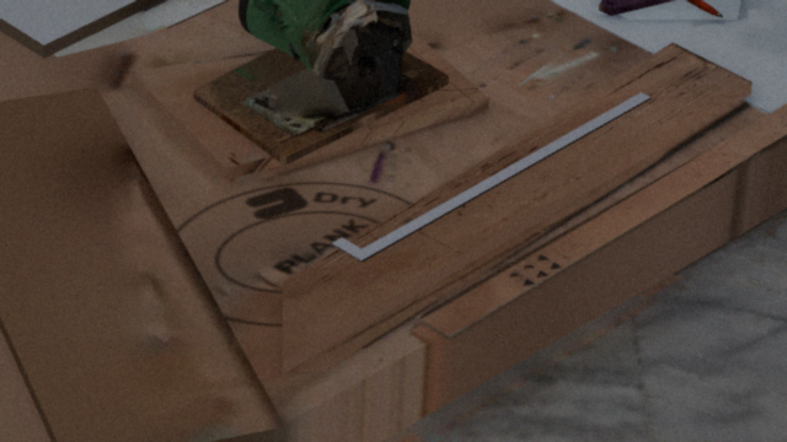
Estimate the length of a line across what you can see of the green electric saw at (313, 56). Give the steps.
True size ≈ 27.3 cm
Edge pixels: (209, 109), (408, 10)
Size in pixels = sqrt((408 - 209)^2 + (109 - 10)^2) = 222 px
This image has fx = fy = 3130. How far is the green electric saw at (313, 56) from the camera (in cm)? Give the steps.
Depth = focal length * true size / size in pixels = 3130 * 27.3 / 222 = 384.9 cm
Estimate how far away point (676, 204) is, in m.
3.755
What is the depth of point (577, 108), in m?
3.891
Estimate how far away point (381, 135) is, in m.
3.848
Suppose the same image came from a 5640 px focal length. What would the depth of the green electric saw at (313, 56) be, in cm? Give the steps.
Depth = focal length * true size / size in pixels = 5640 * 27.3 / 222 = 693.6 cm
